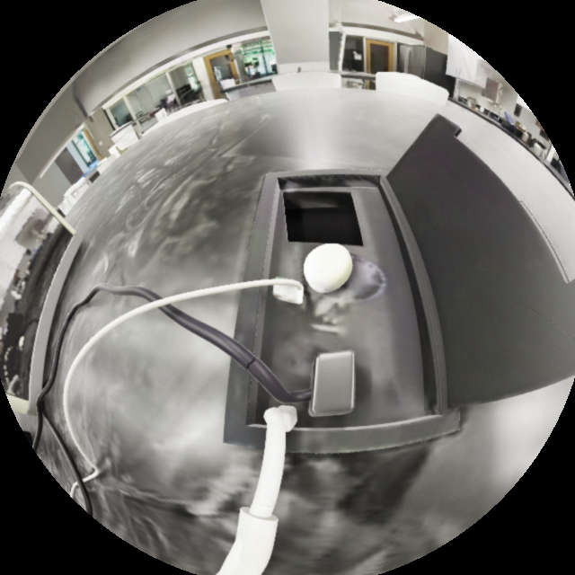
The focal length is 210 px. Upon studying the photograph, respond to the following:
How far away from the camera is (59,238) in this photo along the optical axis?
0.520 ft

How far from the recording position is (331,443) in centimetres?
7.7

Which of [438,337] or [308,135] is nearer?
[438,337]

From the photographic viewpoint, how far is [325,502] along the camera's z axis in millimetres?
62

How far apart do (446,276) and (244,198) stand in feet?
0.567

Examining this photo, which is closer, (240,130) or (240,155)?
(240,155)

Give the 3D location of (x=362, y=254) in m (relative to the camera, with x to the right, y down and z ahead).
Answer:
(0.055, -0.024, 0.143)

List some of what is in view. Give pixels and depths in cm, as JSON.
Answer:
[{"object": "black outlet lid", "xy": [479, 240], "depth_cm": 7.7}, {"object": "white round plug", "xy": [318, 273], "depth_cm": 12.4}, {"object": "white power cable", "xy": [261, 519], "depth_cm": 3.9}]

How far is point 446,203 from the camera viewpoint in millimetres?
99

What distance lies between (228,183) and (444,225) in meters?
0.201

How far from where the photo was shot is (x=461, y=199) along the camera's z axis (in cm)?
8.8

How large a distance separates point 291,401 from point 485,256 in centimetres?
12.1

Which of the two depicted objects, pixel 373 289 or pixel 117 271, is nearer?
pixel 373 289

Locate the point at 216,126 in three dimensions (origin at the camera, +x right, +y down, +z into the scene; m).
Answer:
(-0.165, -0.372, 0.358)

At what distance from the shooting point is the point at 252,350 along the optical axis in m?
0.106

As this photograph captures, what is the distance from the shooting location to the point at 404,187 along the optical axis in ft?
0.461

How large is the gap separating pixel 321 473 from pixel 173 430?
0.278 ft

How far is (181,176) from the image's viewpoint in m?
0.234
